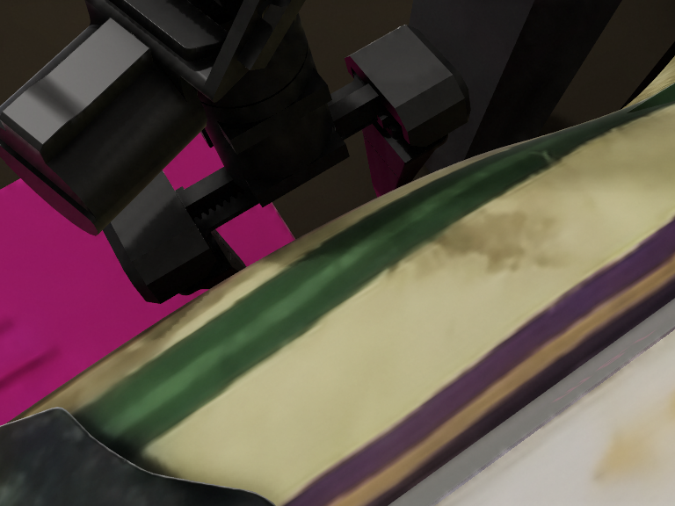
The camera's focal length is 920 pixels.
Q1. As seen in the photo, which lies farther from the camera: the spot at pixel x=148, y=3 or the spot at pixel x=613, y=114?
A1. the spot at pixel x=613, y=114

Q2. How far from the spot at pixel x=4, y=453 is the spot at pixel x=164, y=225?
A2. 12.8 centimetres

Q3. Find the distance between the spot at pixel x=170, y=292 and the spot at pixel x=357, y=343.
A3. 11.4 centimetres

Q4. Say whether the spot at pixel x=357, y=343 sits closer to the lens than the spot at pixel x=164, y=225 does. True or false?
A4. true

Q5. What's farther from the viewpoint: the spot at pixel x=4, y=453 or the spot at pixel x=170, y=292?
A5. the spot at pixel x=170, y=292

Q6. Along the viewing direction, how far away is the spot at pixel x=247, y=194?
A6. 44.5 centimetres

